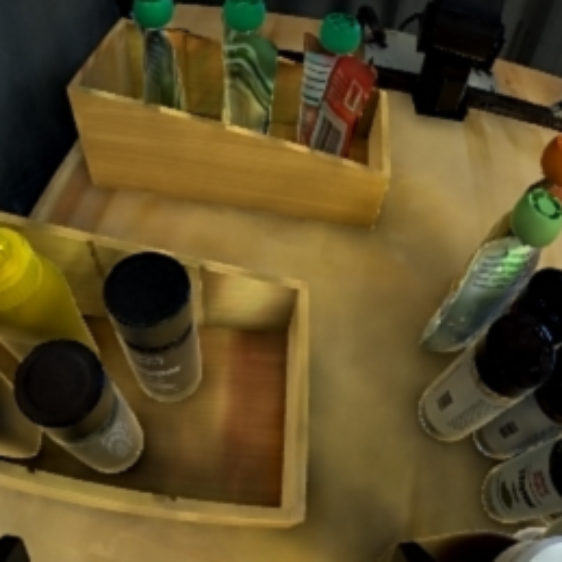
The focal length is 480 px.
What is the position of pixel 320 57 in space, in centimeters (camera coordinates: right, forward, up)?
(3.3, 34.6, 17.2)

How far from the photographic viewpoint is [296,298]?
0.308 m

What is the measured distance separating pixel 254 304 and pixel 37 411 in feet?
0.533

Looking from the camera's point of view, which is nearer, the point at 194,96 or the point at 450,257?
the point at 450,257

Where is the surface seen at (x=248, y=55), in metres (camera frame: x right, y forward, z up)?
(-0.022, 0.334, 0.169)

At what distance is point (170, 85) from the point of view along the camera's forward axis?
1.161 ft

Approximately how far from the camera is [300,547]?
0.906 ft

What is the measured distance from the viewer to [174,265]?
23.3 cm

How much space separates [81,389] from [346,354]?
0.207 metres

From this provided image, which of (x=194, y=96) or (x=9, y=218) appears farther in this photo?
(x=194, y=96)

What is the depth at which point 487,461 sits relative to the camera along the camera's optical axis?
31.5cm

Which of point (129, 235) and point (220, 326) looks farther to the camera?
point (129, 235)

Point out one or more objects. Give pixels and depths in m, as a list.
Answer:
- green capped baby food pouch (335,116): 0.369 m

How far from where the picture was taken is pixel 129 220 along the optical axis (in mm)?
399

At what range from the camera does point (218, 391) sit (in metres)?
0.321

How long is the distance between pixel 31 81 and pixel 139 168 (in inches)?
16.15

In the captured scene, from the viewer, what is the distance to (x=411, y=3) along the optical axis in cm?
82.8

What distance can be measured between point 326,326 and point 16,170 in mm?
571
